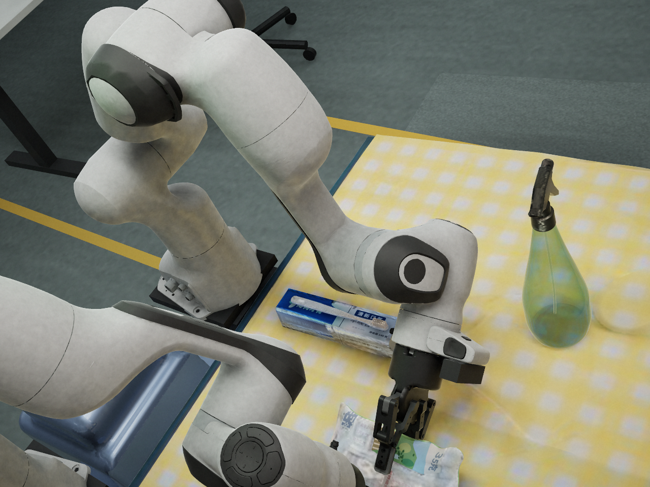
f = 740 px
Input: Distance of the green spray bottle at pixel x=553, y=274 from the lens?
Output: Roughly 1.000 meters from the viewpoint.
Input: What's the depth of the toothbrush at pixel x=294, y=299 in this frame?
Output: 1.269 meters, roughly.
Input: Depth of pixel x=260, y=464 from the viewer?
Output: Roughly 0.762 meters from the viewpoint.
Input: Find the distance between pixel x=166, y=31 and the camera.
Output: Somewhere near 0.823 meters.
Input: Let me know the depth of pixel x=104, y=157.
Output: It's about 1.106 meters away.
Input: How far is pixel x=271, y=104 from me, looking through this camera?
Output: It's roughly 0.808 meters from the lens.
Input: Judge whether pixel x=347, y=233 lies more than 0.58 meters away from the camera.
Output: Yes
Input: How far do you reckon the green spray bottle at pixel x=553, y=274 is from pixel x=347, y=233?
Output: I'd say 0.286 meters.
